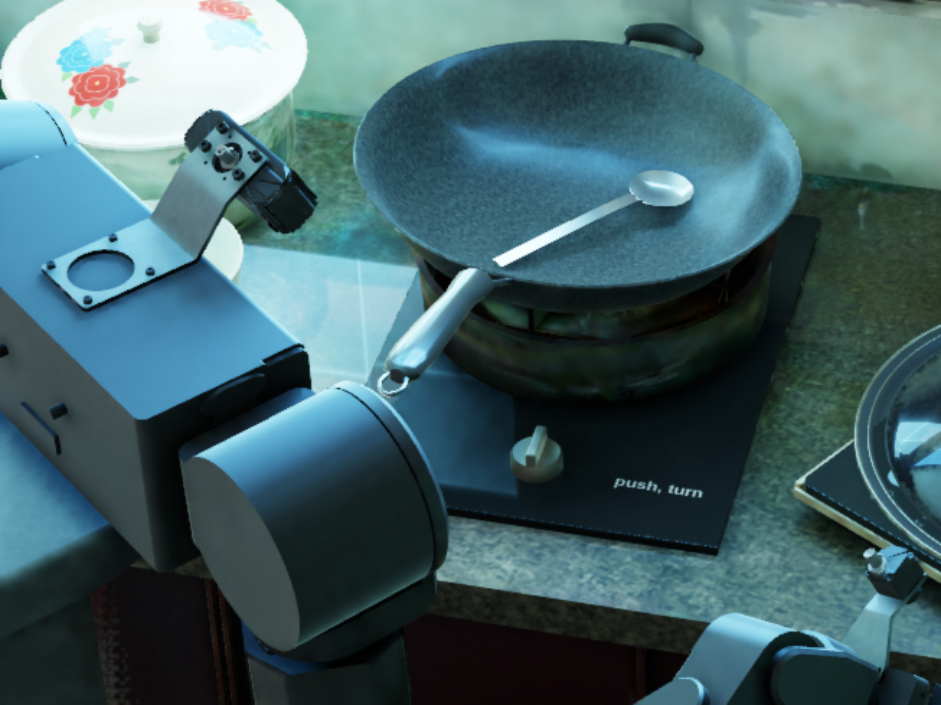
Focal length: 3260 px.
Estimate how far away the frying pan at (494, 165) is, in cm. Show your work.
Physical size ≈ 33.9 cm
Edges: (399, 234), (768, 105)
Size in the image = sqrt((768 - 399)^2 + (234 - 105)^2) = 391 px
Depth = focal length * physical size / size in the image = 3260 * 33.9 / 391 = 282.6 cm
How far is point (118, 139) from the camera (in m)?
2.750
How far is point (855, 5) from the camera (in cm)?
279.8
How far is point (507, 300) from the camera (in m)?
2.583
